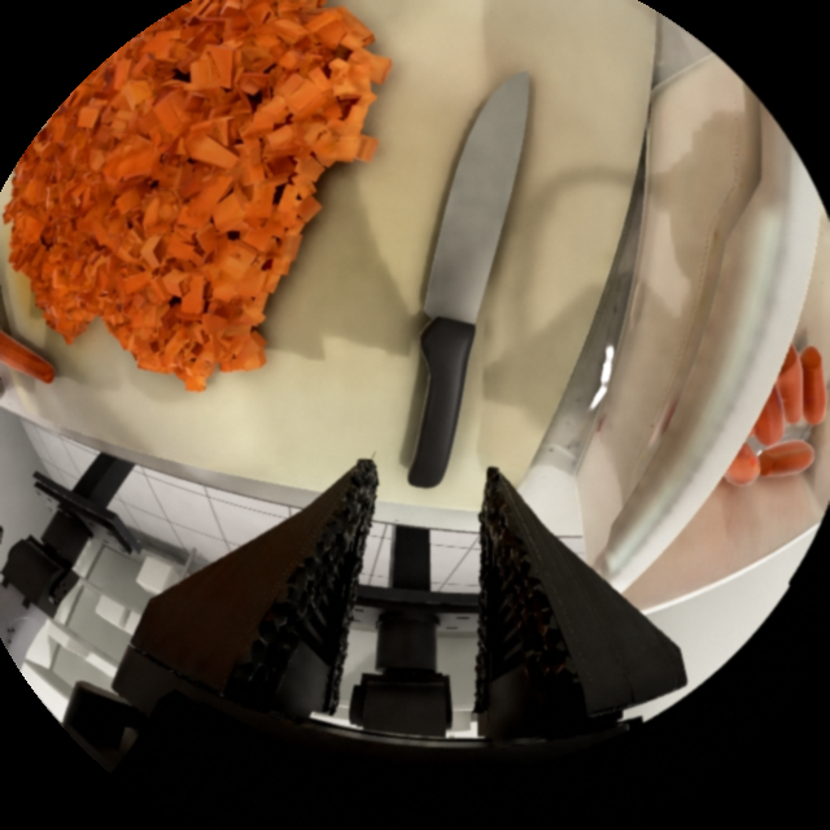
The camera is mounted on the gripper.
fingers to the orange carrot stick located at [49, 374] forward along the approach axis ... 1.9 cm
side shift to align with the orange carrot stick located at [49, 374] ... left by 26.8 cm
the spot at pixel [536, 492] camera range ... 20.2 cm
